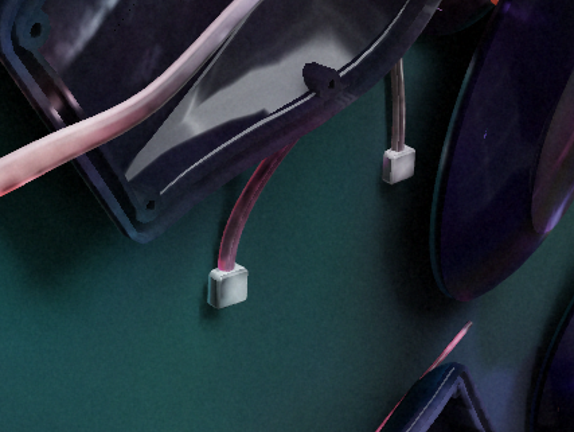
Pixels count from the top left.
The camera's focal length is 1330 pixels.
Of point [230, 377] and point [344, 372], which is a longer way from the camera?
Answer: Point [344, 372]
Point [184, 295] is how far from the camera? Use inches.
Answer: 9.4 inches
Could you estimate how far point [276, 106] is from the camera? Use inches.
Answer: 8.9 inches
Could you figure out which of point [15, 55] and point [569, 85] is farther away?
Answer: Point [569, 85]
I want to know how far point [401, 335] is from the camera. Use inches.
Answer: 12.7 inches
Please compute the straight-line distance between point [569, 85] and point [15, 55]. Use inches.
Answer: 6.5 inches
